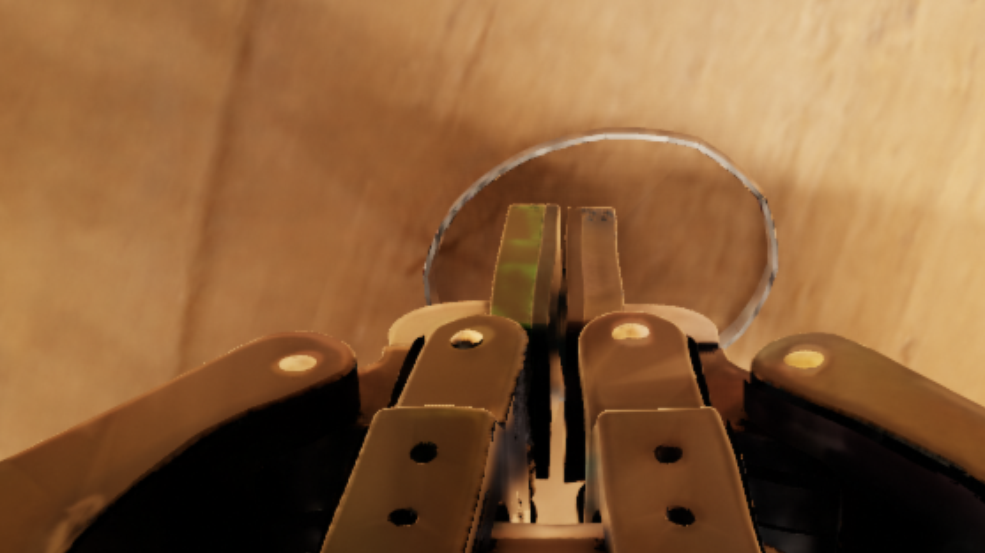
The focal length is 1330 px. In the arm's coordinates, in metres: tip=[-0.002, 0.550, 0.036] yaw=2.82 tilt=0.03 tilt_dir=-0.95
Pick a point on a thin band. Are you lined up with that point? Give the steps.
Thin band: pixel (428, 272)
Where the gripper would land: (565, 237)
Gap right in the picture ≈ -0.021 m
Gap up in the picture ≈ -0.004 m
Picture right, in the arm's axes = (cos(yaw), sin(yaw)) = (cos(2.82), sin(2.82)) = (-0.949, 0.316)
Picture up, in the arm's axes = (-sin(yaw), cos(yaw)) = (-0.316, -0.949)
Move = gap right * picture right + gap up * picture up = -0.021 * (-0.949, 0.316) + (-0.004) * (-0.316, -0.949) = (0.021, -0.003) m
Target = tip + move = (-0.002, 0.550) + (0.021, -0.003) = (0.019, 0.547) m
Length of the move = sqrt(0.021^2 + (-0.003)^2) = 0.021 m
Lined up (within 0.02 m)? 0.021 >= 0.02, so no
